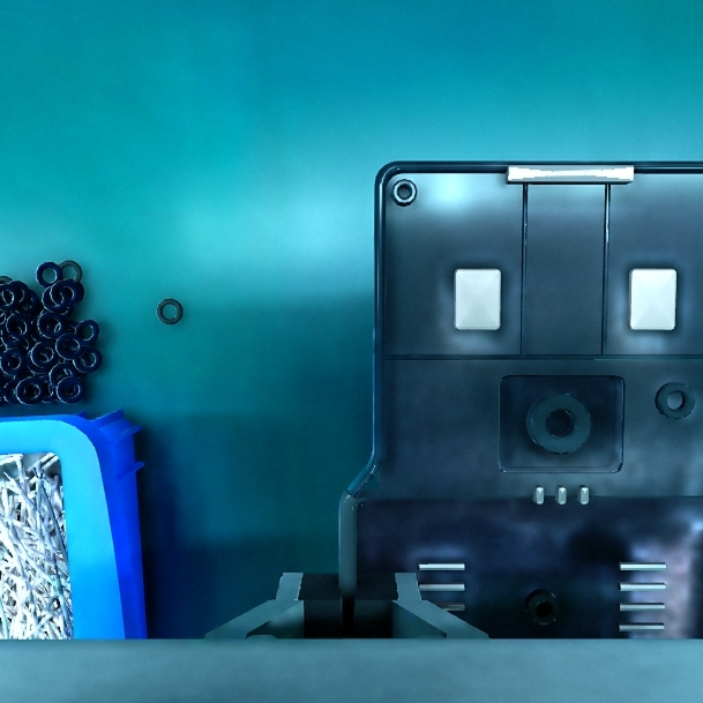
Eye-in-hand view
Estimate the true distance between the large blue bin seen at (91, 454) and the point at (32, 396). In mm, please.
85 millimetres.
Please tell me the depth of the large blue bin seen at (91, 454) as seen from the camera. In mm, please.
214 millimetres.
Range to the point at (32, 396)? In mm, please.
280 millimetres.
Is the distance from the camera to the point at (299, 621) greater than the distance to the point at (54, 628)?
No.
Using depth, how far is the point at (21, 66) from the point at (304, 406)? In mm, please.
189 millimetres.
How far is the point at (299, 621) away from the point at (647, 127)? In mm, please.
247 millimetres.
